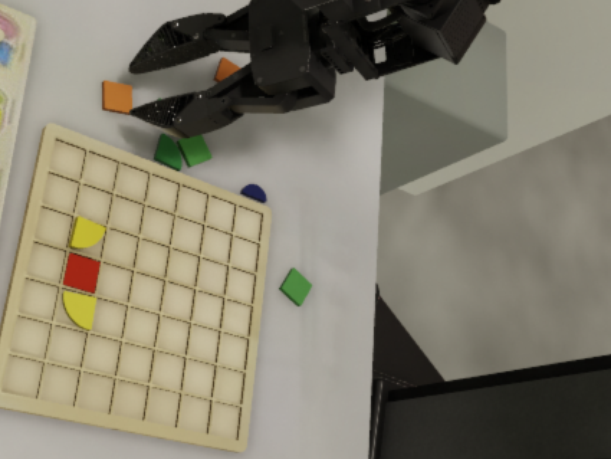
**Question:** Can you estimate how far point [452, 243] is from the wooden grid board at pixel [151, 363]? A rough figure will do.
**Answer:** 1.45 meters

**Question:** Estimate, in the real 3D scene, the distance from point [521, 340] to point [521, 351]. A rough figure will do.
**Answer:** 0.03 meters

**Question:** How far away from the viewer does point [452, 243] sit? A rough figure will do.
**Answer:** 2.09 meters

